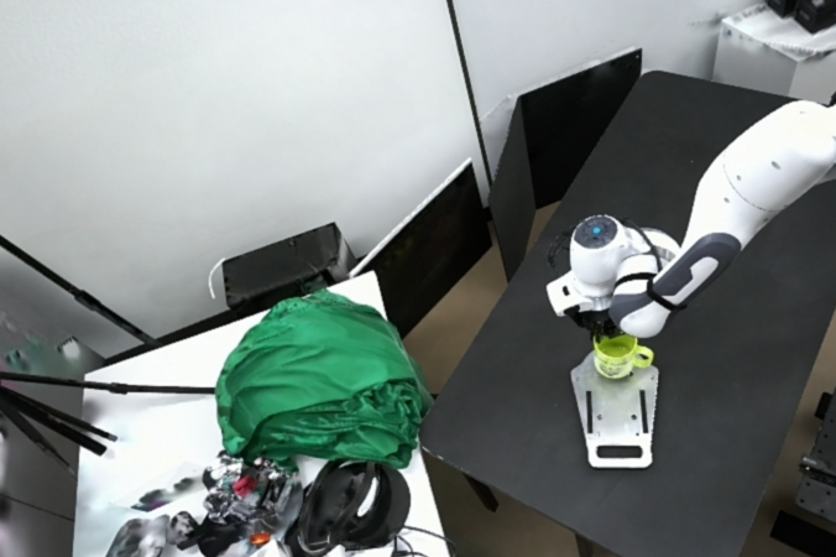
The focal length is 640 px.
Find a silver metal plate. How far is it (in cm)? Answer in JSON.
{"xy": [623, 428], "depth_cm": 133.0}
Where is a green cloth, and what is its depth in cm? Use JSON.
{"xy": [359, 397], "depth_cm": 140.8}
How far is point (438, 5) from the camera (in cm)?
183.1
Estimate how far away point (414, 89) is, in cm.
202.7
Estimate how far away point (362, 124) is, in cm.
206.7
